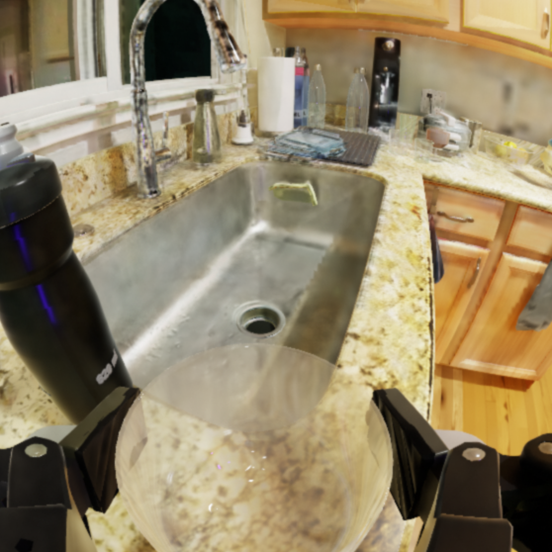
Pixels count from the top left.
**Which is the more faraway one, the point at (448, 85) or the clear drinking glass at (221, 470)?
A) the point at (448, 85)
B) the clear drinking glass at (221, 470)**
A

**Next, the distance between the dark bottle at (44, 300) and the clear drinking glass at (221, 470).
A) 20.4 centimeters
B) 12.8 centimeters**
B

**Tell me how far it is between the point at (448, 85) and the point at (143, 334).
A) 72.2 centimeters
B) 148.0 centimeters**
B

